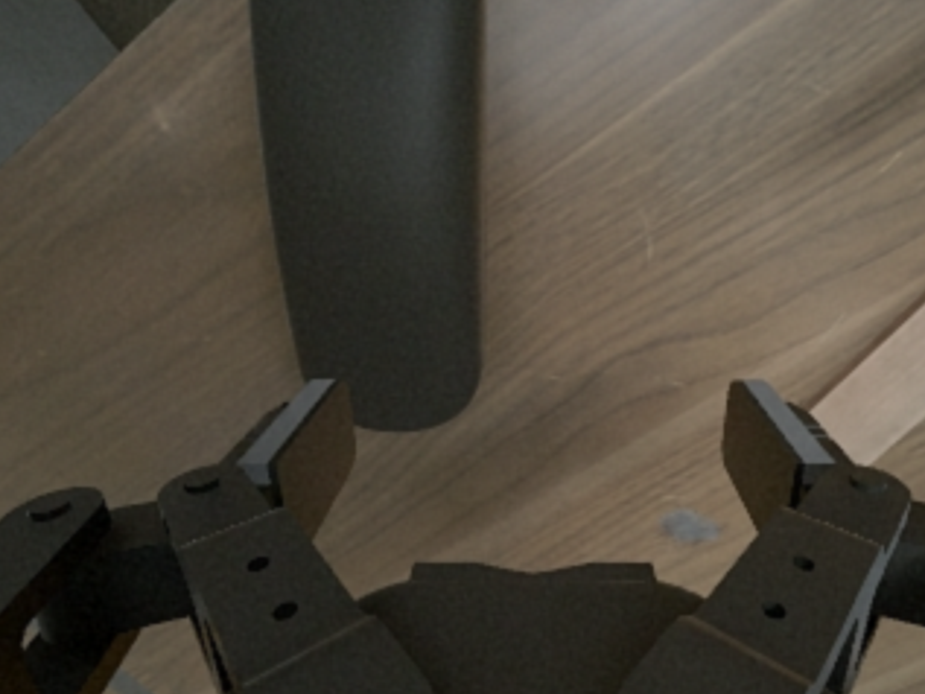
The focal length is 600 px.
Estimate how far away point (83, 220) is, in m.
0.210
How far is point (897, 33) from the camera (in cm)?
18.7
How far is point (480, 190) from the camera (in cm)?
18.0
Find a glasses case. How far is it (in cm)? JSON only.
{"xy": [345, 62], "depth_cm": 15.4}
